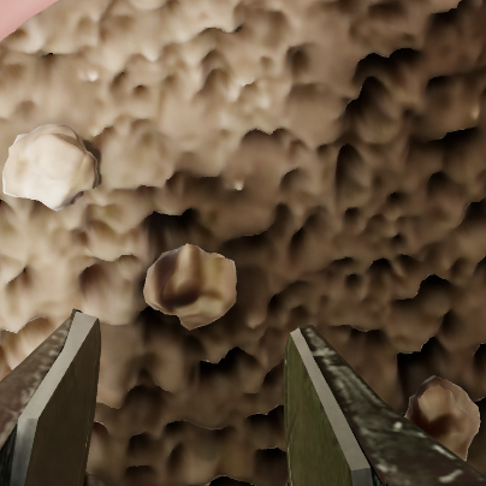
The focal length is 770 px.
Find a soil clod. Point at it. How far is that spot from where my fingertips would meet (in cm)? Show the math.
Where the fingertips would meet: pixel (190, 314), depth ≈ 14.1 cm
Soil clod: pixel (182, 289), depth ≈ 16.4 cm
Forward = object depth − fingertip depth = 16.4 − 14.1 = 2.3 cm
Right of the fingertips ≈ -0.2 cm
Down from the fingertips ≈ -0.4 cm
Straight-line distance = √(forward² + right² + down²) = √(2.3² + (-0.2)² + (-0.4)²) = 2.3 cm
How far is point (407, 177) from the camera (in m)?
0.178
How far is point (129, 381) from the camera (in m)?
0.183
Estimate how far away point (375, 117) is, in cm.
17.9
